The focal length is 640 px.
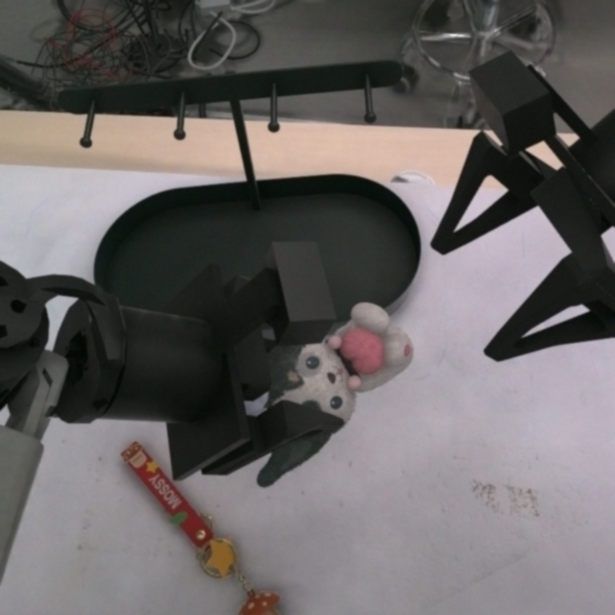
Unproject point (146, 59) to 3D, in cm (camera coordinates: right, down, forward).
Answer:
(-38.7, -59.5, 154.3)

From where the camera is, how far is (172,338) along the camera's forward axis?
0.318 meters

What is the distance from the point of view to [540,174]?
1.319 ft

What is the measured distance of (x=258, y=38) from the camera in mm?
1580

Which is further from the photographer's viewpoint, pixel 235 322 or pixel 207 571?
pixel 207 571

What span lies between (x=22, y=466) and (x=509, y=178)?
0.315 metres

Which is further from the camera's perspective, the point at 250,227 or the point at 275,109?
the point at 250,227

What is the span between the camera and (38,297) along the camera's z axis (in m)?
0.268

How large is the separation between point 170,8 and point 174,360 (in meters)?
1.541

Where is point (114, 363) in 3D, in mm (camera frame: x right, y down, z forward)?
(-86, 25, 286)

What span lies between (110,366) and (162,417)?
0.169ft

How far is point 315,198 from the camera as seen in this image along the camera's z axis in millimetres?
632

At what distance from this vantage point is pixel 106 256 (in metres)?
0.606

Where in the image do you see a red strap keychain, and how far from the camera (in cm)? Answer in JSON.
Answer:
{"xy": [150, 476], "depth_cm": 51.7}

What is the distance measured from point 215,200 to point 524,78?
0.391 meters

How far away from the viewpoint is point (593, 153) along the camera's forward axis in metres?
0.332

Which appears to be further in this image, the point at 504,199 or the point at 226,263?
the point at 226,263

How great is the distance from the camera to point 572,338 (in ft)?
1.153
